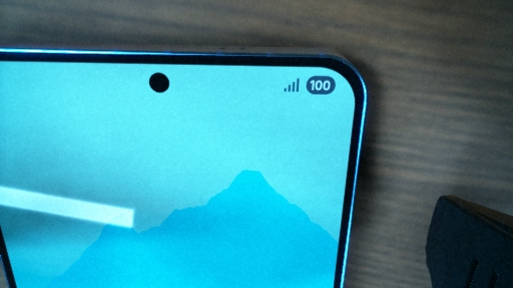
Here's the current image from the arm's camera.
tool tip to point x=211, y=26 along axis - 12 millimetres
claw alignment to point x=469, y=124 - right 56 millimetres, up 17 millimetres
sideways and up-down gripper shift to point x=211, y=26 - right 6 millimetres, up 35 millimetres
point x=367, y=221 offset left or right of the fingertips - right 38 millimetres
